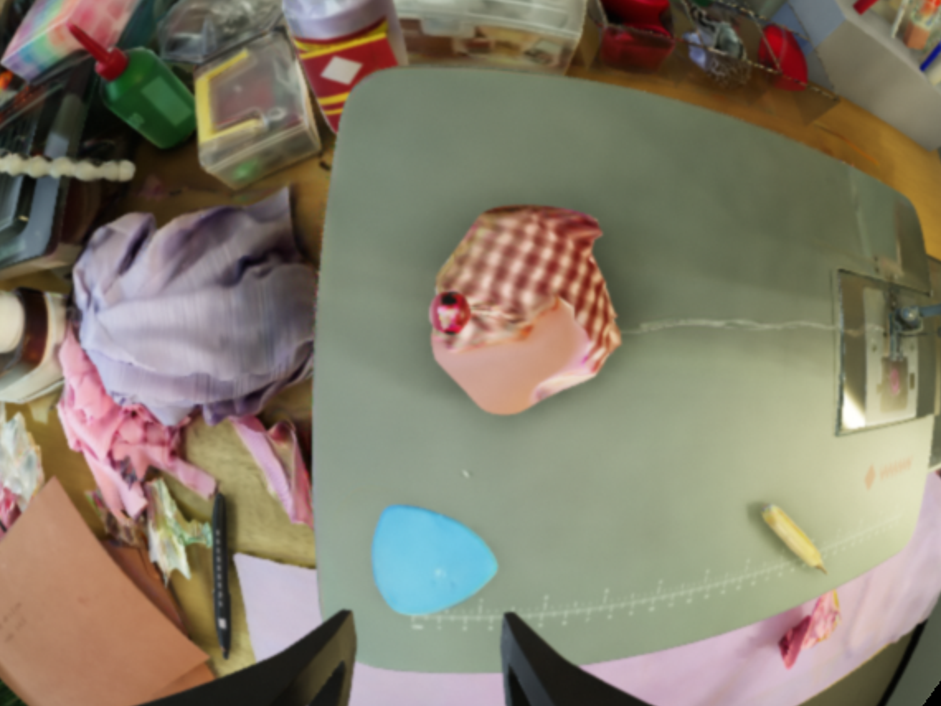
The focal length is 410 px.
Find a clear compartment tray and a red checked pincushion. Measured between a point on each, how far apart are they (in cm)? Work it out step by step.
Clear compartment tray: pixel (671, 55), depth ≈ 20.8 cm
Red checked pincushion: pixel (535, 304), depth ≈ 10.6 cm
Difference in the image plane ≈ 22.8 cm
Depth difference = 20.8 − 10.6 = 10.2 cm
Distance = √(difference in the image plane² + depth difference²) = √(22.8² + 10.2²) = 25.0 cm
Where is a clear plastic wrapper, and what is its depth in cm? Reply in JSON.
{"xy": [0, 451], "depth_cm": 18.7}
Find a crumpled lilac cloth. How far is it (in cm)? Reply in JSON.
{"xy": [195, 314], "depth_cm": 18.2}
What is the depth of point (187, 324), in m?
0.180
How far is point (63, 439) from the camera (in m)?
0.230
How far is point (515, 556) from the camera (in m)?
0.137
